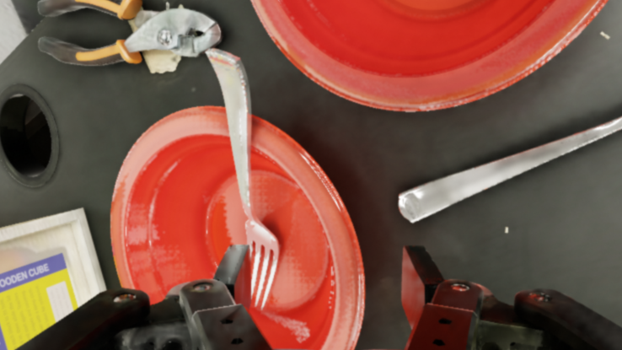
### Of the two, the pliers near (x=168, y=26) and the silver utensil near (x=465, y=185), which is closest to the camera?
silver utensil

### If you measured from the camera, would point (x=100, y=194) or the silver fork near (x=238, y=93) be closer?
silver fork near (x=238, y=93)

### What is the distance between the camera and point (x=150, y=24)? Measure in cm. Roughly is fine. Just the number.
35

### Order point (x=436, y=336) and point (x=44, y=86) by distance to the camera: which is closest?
point (x=436, y=336)

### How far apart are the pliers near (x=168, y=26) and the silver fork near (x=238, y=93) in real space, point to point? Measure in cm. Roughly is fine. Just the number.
12

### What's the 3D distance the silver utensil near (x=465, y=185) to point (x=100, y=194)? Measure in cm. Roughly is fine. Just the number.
28

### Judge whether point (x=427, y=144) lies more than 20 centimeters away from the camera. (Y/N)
Y.

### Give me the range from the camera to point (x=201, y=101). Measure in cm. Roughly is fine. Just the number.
35

